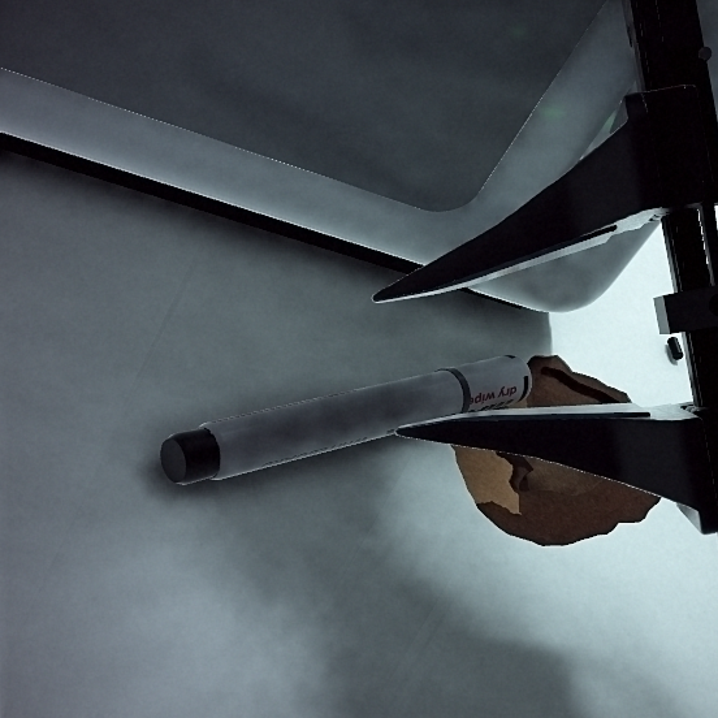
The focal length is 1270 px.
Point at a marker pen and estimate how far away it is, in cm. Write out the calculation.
Location: (383, 411)
Endpoints: (339, 393), (352, 444)
Size in the image = √((352 - 339)² + (444 - 393)²) = 53 px
Real size ≈ 1.5 cm
Depth = focal length × real size / size in the image = 1270 × 1.5 / 53 = 35.9 cm
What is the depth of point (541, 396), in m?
0.45
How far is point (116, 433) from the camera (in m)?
0.34
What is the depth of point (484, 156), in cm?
39.2
